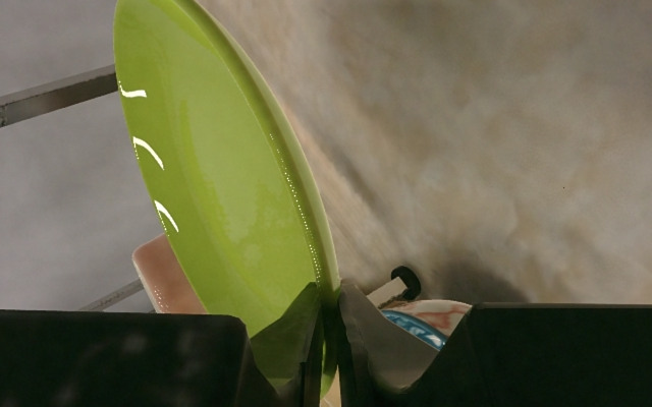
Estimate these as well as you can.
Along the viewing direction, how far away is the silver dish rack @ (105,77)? 13.8 in
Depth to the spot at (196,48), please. 5.8 in
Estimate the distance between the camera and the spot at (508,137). 7.8 in
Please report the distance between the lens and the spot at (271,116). 3.9 in
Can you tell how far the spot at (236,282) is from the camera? 8.2 in
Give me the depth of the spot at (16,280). 27.7 in
